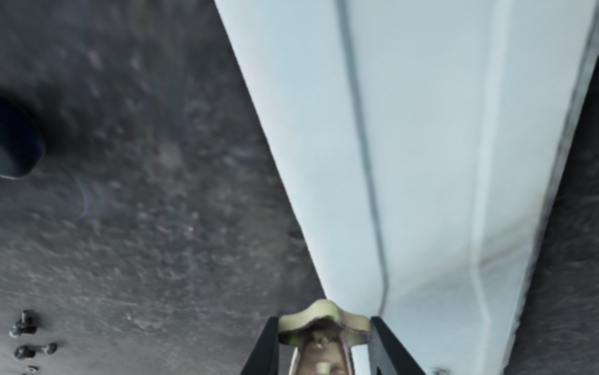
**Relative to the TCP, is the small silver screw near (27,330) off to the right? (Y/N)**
N.

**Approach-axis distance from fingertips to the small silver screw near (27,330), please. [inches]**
3.4

